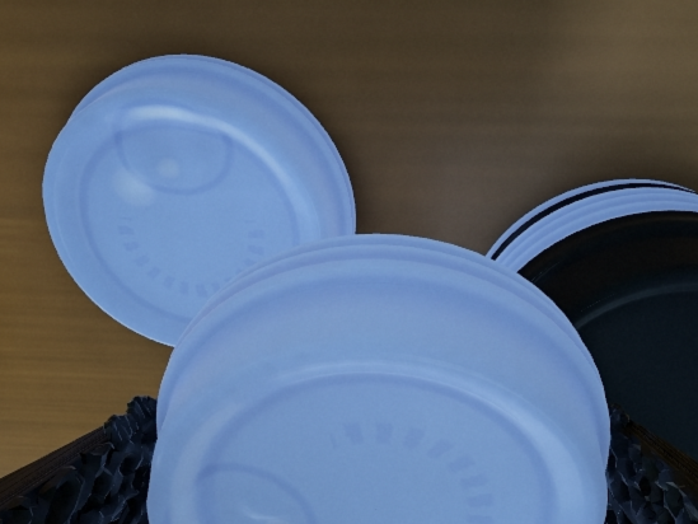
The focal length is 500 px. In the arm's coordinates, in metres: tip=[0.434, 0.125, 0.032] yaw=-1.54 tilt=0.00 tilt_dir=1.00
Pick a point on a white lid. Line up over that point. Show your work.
White lid: at (642, 205)
Where the gripper would land: (391, 286)
Offset right in the picture ≈ 0.057 m
Offset up in the picture ≈ 0.033 m
Picture right, in the arm's axes = (cos(yaw), sin(yaw)) = (cos(-1.54), sin(-1.54)) = (0.031, -1.000)
Picture up, in the arm's axes = (-sin(yaw), cos(yaw)) = (1.000, 0.031)
Move = offset right * picture right + offset up * picture up = 0.057 * (0.031, -1.000) + 0.033 * (1.000, 0.031) = (0.035, -0.056) m
New position = tip + move = (0.434, 0.125) + (0.035, -0.056) = (0.469, 0.069) m
Distance to move = sqrt(0.035^2 + (-0.056)^2) = 0.066 m
Lined up before moving (within 0.02 m)? 0.066 >= 0.02, so no
